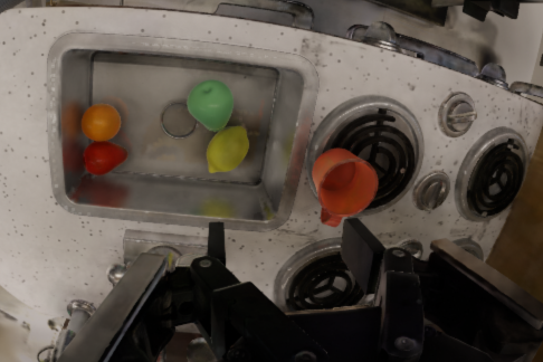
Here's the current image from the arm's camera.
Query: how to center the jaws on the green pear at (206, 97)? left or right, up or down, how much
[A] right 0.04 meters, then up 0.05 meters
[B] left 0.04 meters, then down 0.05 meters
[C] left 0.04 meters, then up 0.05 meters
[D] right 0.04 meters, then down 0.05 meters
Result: [C]
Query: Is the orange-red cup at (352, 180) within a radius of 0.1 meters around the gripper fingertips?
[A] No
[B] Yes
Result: [A]
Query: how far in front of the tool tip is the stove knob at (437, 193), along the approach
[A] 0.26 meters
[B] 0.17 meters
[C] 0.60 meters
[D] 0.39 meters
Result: [B]
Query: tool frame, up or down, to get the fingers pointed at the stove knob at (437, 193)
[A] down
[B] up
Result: [A]
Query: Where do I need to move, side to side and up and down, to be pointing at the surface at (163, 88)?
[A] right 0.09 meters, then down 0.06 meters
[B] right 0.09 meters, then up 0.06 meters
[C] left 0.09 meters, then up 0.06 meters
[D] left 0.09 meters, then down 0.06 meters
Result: [C]
